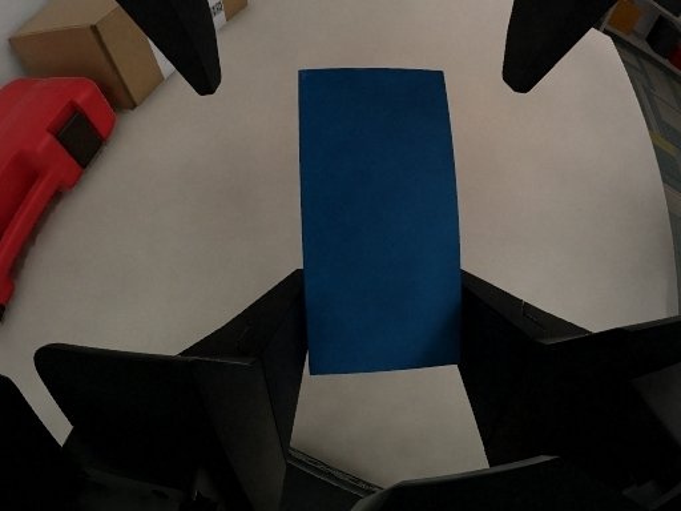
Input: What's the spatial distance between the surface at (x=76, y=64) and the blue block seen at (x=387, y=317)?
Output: The blue block seen at (x=387, y=317) lies at a distance from the surface at (x=76, y=64) of about 39.4 cm.
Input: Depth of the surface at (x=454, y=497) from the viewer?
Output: The surface at (x=454, y=497) lies at roughly 2.1 cm from the camera.
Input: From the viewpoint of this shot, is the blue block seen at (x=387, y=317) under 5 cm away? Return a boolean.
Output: False
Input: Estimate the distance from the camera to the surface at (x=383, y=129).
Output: The z-distance from the camera to the surface at (x=383, y=129) is 8.4 cm.
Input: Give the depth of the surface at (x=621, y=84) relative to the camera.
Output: In camera coordinates, the surface at (x=621, y=84) has a depth of 34.9 cm.
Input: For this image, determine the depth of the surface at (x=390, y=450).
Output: Relative to the camera, the surface at (x=390, y=450) sits at a depth of 18.4 cm.
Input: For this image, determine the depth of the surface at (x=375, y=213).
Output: The surface at (x=375, y=213) sits 8.5 cm from the camera.
